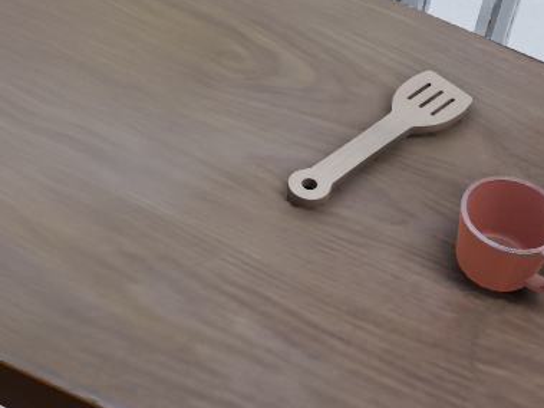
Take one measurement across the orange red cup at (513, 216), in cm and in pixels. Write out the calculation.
Actual size ≈ 6.5 cm
Endpoints: (513, 177), (513, 289)
Apparent size = 289 − 177 = 112 px
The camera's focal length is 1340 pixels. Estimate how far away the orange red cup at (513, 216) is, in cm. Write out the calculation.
Distance = focal length × actual size / apparent size = 1340 × 6.5 / 112 = 77.8 cm
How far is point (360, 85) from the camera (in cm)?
86.5
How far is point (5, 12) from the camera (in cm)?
84.0
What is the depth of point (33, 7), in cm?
84.9
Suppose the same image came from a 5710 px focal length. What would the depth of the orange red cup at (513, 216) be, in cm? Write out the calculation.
Distance = focal length × actual size / apparent size = 5710 × 6.5 / 112 = 331.4 cm
